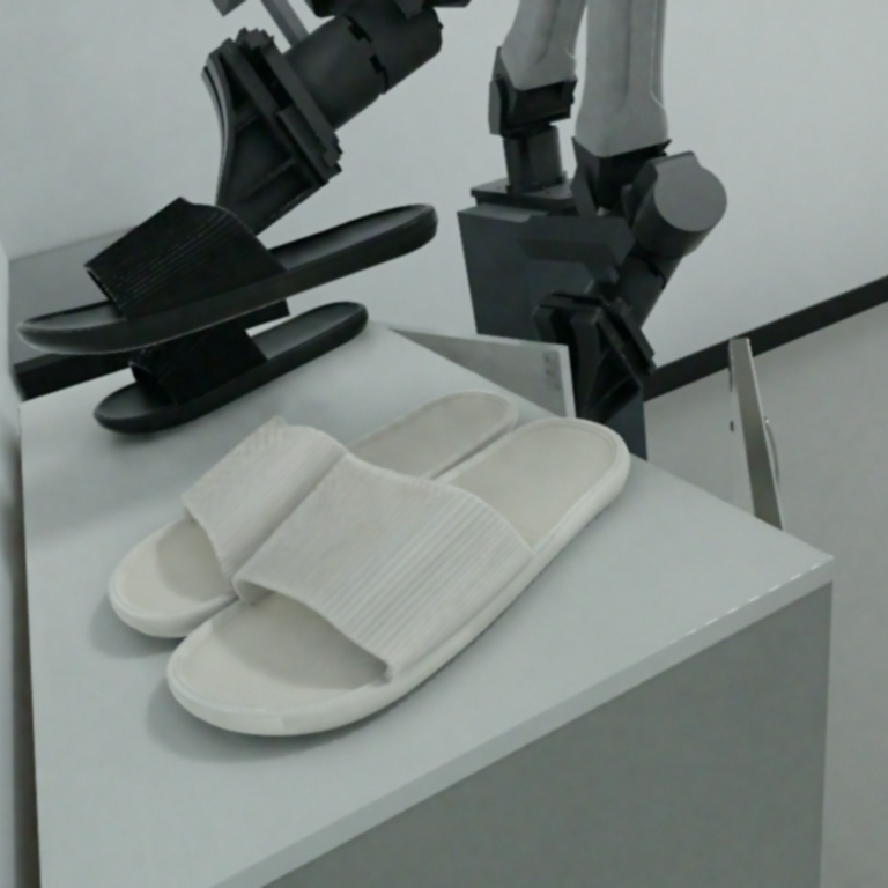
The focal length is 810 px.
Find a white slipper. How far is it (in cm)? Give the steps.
Pixel: (495, 517)
Edge pixels: (316, 486), (470, 640)
Apparent size = sqrt((470 - 316)^2 + (640 - 486)^2) = 218 px
Actual size: about 9.4 cm
Distance from the camera = focal length * actual size / apparent size = 810 * 9.4 / 218 = 34.9 cm
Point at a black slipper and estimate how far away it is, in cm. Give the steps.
Pixel: (180, 291)
Edge pixels: (202, 203), (241, 314)
Apparent size = sqrt((241 - 202)^2 + (314 - 203)^2) = 118 px
Actual size: about 6.5 cm
Distance from the camera = focal length * actual size / apparent size = 810 * 6.5 / 118 = 44.6 cm
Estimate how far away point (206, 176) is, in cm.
174.1
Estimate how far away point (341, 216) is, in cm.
189.2
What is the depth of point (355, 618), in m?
0.301
